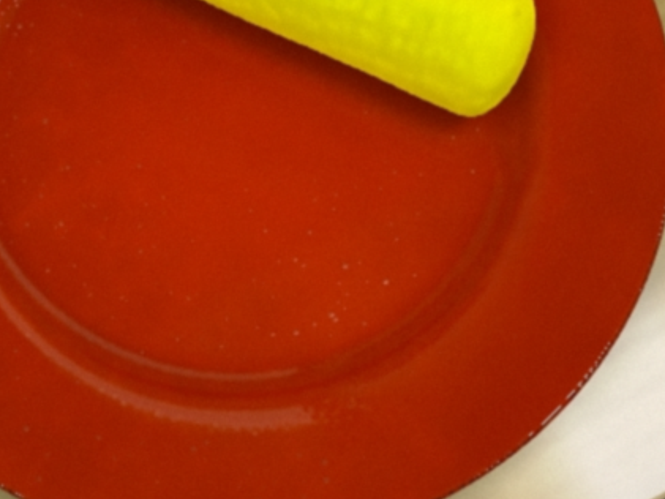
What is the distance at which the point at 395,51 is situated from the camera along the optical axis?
0.305 meters

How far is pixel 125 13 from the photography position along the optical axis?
34.0 cm

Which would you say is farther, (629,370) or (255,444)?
(629,370)

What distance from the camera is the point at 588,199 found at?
1.036 ft

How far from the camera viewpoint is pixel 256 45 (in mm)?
339

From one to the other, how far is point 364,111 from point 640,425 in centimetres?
12.6

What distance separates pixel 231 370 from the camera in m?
0.315

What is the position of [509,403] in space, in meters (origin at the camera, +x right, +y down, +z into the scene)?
(0.049, 0.043, 0.298)

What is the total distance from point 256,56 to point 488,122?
3.01 inches

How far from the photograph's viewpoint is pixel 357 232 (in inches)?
12.84

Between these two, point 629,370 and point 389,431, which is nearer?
point 389,431

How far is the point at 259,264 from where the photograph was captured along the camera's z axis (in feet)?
1.059

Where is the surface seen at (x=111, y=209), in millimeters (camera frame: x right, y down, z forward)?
(-68, -12, 325)

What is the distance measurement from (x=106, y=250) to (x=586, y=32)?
0.528 ft

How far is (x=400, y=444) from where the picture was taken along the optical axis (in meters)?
0.296

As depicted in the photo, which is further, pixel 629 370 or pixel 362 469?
pixel 629 370

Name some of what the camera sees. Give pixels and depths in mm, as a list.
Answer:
- yellow corn [474,56]: 300 mm

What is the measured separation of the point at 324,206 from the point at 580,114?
8.2 cm
